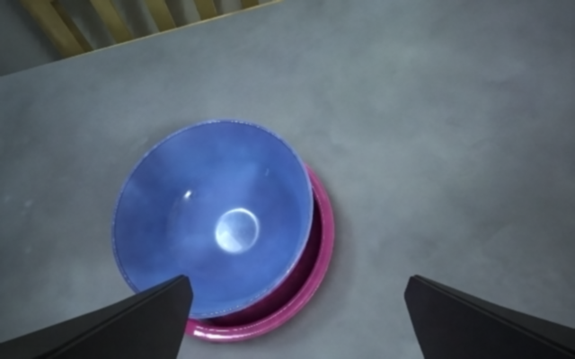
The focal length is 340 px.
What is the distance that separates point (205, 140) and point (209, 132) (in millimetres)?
10

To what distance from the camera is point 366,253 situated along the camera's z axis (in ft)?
0.941

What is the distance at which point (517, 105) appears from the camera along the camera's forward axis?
1.060 ft

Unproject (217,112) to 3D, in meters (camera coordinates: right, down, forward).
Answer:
(-0.075, -0.073, 0.370)

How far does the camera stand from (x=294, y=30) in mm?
404

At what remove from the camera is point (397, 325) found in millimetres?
262

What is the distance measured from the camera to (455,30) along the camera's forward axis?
1.213ft

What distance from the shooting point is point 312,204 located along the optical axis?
0.760 feet

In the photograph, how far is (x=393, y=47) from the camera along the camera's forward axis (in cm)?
37.2

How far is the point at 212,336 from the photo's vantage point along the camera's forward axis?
0.262 meters

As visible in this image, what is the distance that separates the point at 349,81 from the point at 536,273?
0.239 metres

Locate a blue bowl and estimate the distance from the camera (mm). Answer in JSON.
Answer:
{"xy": [243, 230], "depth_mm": 303}

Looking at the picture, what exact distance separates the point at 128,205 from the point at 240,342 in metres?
0.139

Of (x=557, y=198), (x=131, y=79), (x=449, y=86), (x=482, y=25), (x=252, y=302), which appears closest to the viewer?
(x=252, y=302)

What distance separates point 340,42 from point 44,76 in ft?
1.216

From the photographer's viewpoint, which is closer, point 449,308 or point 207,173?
point 449,308

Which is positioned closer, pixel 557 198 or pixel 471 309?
pixel 471 309

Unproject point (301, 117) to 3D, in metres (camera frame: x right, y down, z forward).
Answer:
(0.014, -0.064, 0.352)
